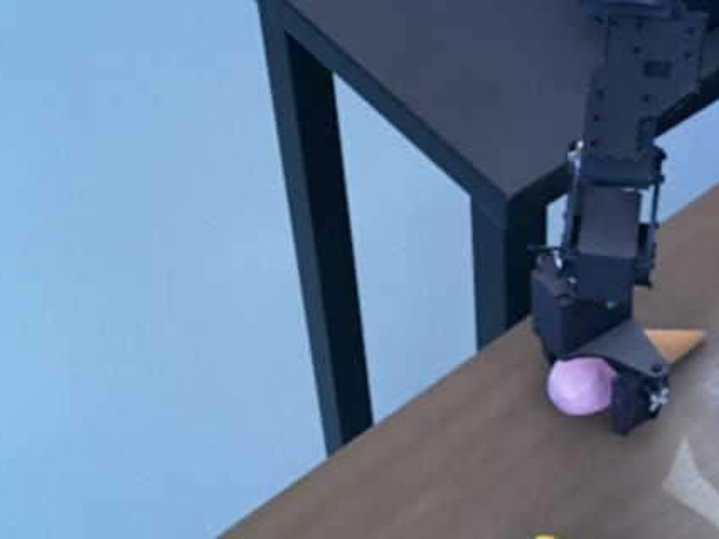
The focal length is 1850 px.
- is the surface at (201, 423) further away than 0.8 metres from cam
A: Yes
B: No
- A
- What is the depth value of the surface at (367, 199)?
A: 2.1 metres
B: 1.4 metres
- A
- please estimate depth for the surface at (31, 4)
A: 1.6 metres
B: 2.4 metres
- B
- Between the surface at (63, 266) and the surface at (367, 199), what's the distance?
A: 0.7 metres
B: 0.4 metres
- B
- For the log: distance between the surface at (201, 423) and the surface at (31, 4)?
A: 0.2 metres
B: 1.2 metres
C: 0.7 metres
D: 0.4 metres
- C
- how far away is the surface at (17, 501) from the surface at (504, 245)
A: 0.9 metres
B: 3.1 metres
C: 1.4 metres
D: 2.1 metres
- A
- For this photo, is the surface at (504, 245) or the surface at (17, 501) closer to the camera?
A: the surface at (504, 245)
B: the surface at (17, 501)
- A
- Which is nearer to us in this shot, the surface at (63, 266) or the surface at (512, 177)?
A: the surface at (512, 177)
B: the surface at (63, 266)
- A
